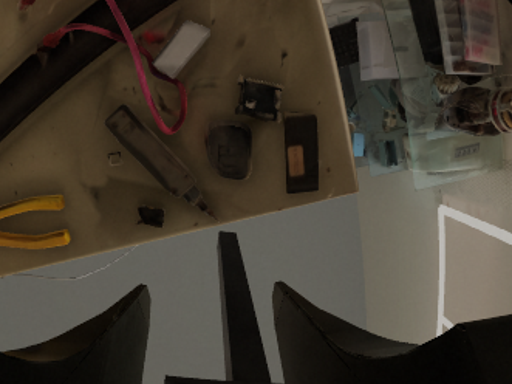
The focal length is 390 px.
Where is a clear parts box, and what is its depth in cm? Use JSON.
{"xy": [471, 2], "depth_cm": 68.4}
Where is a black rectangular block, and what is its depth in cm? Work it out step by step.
Location: (296, 157)
Endpoints: (300, 113), (303, 191)
Size in pixels = √((303 - 300)² + (191 - 113)²) = 78 px
Physical size ≈ 7.8 cm
Distance = focal length · physical size / size in pixels = 390 · 7.8 / 78 = 39.0 cm
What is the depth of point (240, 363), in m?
0.516
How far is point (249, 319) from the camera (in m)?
0.643
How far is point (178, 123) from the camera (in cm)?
34.2
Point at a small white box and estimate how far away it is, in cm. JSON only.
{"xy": [183, 37], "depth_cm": 31.8}
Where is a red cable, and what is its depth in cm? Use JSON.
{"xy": [48, 41], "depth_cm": 31.1}
